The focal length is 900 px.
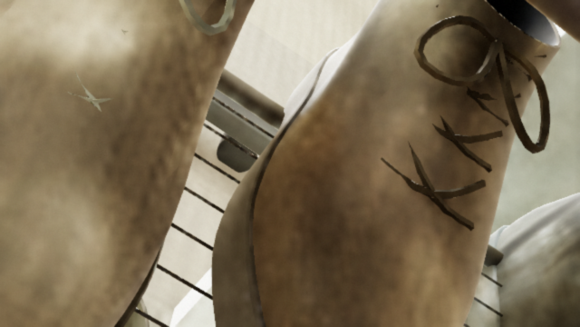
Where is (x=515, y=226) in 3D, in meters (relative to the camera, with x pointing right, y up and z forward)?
(0.141, -0.039, 0.563)

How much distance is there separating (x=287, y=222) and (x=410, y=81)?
0.266 ft

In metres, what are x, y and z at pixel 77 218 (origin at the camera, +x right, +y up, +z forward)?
(-0.061, -0.016, 0.260)

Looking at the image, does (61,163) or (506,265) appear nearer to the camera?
(61,163)

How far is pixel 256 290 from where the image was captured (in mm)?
304

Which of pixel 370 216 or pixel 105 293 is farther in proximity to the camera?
pixel 370 216

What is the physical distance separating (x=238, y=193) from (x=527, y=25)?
189mm

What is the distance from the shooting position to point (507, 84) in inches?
13.26

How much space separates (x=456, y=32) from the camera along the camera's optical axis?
0.36 metres

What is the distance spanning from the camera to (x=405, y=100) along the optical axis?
0.35m

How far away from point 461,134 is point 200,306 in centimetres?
45.6

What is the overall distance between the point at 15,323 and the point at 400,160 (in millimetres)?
155

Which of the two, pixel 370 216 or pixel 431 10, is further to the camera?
pixel 431 10

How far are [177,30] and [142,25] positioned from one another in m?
0.01

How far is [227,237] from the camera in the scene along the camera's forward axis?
1.122ft

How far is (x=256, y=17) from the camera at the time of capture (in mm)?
1361

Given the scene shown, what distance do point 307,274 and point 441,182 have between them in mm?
73

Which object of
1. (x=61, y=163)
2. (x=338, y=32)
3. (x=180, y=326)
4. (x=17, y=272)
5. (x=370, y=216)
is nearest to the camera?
(x=17, y=272)

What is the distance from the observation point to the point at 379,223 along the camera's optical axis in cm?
31.3

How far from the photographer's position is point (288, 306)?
28.9cm

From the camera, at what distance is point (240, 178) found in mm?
1037

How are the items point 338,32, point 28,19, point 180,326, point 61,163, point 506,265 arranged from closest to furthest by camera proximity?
point 61,163 → point 28,19 → point 506,265 → point 180,326 → point 338,32

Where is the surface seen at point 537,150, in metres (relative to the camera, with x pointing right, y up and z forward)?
(0.092, 0.005, 0.332)
